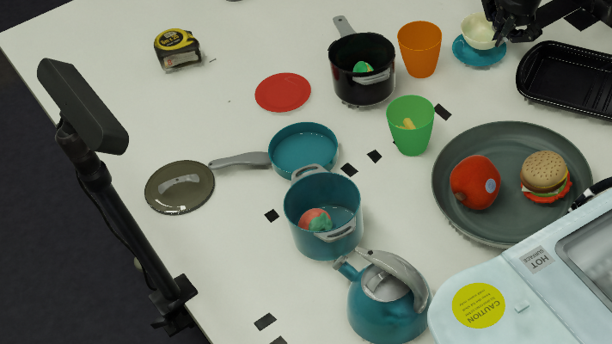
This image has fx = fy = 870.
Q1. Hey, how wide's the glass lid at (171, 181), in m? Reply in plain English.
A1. From the image, the width of the glass lid at (171, 181) is estimated at 0.11 metres.

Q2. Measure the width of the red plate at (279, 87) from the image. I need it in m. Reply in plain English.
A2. Side to side, the width of the red plate at (279, 87) is about 0.10 metres.

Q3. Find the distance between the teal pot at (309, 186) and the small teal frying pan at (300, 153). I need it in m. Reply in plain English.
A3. The direct distance between the teal pot at (309, 186) and the small teal frying pan at (300, 153) works out to 0.13 metres.

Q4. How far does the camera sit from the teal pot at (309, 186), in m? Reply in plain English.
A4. The teal pot at (309, 186) sits 1.32 metres from the camera.

